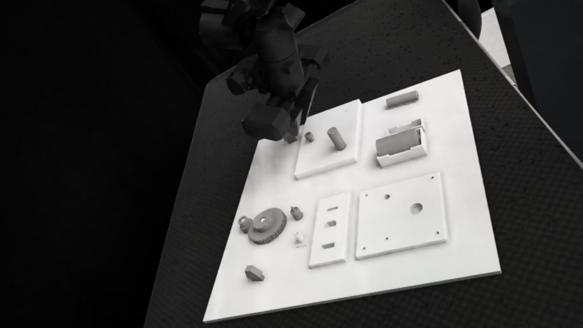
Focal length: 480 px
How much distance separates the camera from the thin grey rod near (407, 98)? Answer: 756 millimetres
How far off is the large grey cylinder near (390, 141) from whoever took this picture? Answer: 666 millimetres
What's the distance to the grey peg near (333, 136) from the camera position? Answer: 726 millimetres
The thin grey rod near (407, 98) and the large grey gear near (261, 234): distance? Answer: 313 millimetres
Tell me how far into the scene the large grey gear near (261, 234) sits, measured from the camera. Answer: 699 millimetres
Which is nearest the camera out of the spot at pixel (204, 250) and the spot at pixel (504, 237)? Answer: The spot at pixel (504, 237)
